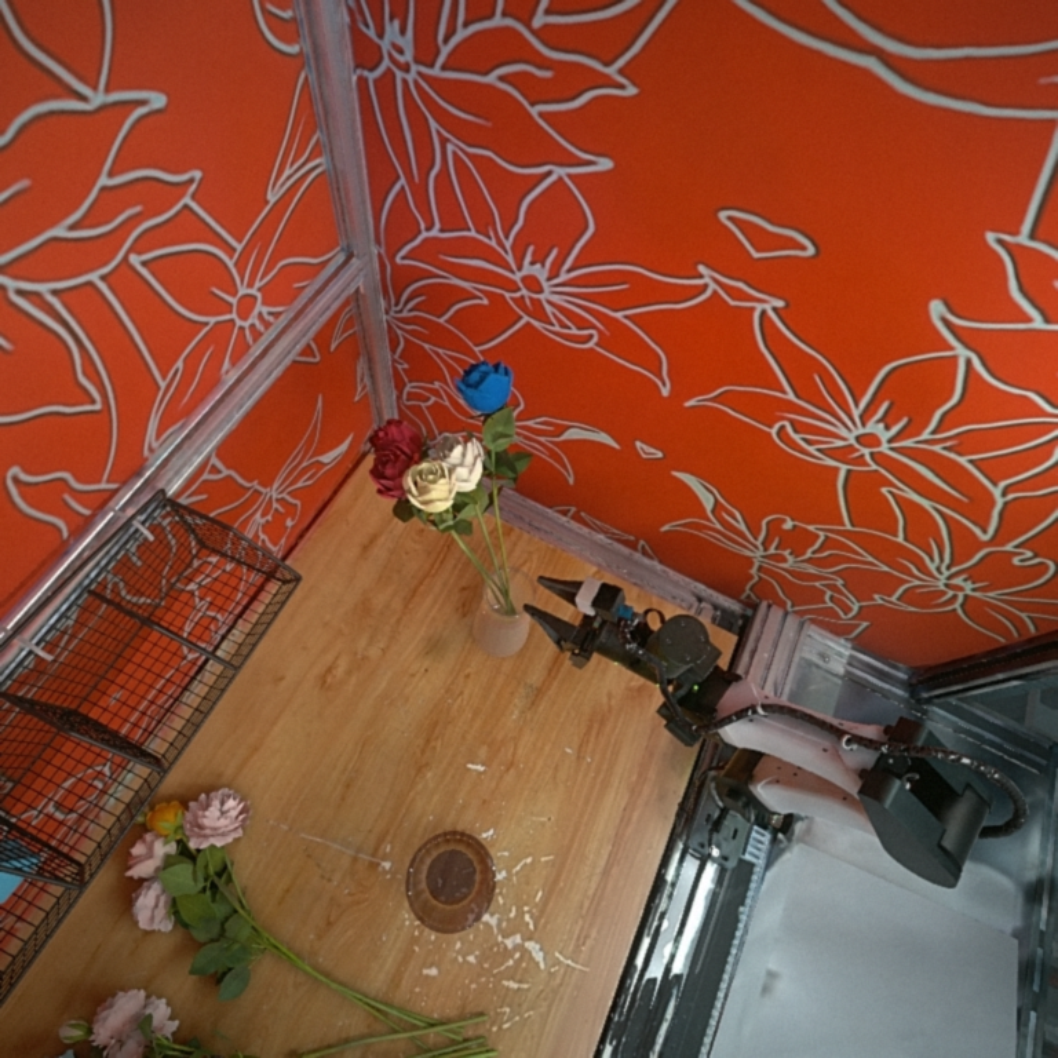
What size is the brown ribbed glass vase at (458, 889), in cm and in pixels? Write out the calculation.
Real size ≈ 9.7 cm
Edge pixels: (418, 848), (484, 915)
Apparent size = √((484 − 418)² + (915 − 848)²) = 94 px
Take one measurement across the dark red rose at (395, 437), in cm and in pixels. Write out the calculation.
Real size ≈ 5.8 cm
Edge pixels: (373, 435), (426, 441)
Apparent size = √((426 − 373)² + (441 − 435)²) = 53 px
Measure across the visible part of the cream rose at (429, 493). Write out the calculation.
Real size ≈ 4.7 cm
Edge pixels: (405, 490), (454, 496)
Apparent size = √((454 − 405)² + (496 − 490)²) = 49 px
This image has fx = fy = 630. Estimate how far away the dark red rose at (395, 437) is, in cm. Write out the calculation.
Depth = focal length × real size ÷ apparent size = 630 × 5.8 ÷ 53 = 68.9 cm
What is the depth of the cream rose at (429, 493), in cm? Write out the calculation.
Depth = focal length × real size ÷ apparent size = 630 × 4.7 ÷ 49 = 60.4 cm
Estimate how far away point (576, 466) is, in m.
1.009
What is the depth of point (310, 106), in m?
0.627
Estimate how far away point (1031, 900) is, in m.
0.937
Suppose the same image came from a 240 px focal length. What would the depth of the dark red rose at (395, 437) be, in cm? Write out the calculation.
Depth = focal length × real size ÷ apparent size = 240 × 5.8 ÷ 53 = 26.3 cm
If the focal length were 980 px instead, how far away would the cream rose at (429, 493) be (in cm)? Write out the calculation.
Depth = focal length × real size ÷ apparent size = 980 × 4.7 ÷ 49 = 94.0 cm
